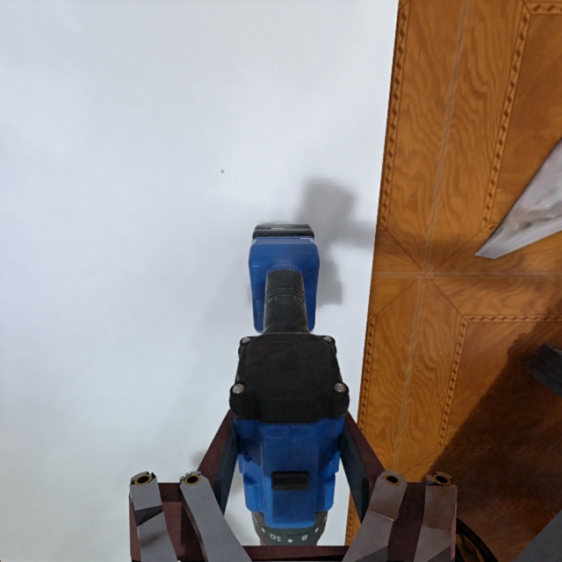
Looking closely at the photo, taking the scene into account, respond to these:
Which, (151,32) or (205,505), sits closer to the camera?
(205,505)

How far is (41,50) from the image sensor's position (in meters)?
0.354

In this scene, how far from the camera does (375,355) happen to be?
1.643 ft

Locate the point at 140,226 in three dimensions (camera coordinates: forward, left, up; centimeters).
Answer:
(41.5, 18.8, 7.3)

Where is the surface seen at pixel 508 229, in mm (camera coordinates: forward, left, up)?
(435, -321, 72)

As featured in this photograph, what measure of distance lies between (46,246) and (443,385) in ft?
2.109

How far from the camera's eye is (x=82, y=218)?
41.1 cm

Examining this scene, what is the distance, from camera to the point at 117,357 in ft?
1.555

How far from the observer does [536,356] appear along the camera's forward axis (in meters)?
0.446

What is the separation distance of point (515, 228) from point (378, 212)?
19.5 centimetres

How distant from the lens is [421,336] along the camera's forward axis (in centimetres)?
49.2

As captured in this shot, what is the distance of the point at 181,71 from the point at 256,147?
0.392ft

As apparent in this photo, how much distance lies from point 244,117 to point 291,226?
14.6 centimetres

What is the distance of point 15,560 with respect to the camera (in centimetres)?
60.6

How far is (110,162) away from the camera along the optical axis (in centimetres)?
39.0

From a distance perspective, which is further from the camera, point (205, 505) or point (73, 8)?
point (73, 8)

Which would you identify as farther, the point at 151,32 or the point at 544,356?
the point at 544,356

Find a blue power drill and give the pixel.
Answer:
(291, 400)
